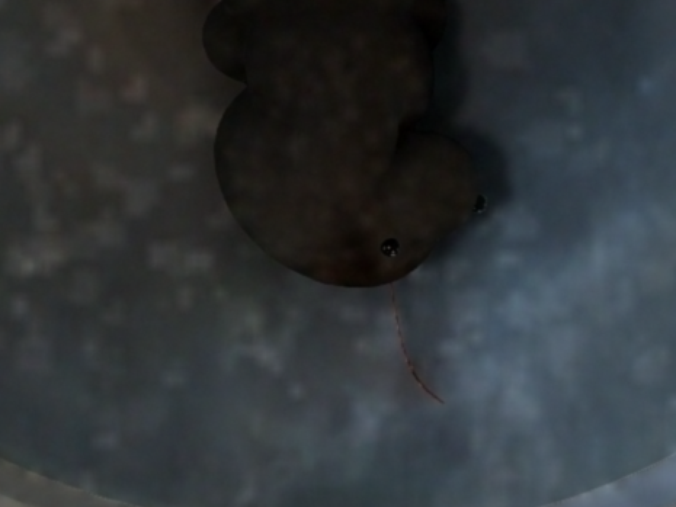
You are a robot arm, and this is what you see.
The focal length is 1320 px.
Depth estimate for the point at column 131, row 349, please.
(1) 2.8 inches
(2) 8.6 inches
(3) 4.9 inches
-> (2) 8.6 inches
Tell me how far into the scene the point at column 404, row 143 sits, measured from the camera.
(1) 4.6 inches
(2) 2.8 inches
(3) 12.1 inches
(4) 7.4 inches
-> (4) 7.4 inches
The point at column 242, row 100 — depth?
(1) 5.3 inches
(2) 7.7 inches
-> (2) 7.7 inches
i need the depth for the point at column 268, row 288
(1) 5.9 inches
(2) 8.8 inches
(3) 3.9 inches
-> (2) 8.8 inches
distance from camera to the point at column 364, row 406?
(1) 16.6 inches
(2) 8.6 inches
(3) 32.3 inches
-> (2) 8.6 inches
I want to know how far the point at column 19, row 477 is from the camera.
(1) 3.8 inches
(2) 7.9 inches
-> (2) 7.9 inches
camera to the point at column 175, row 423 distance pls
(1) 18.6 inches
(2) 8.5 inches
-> (2) 8.5 inches
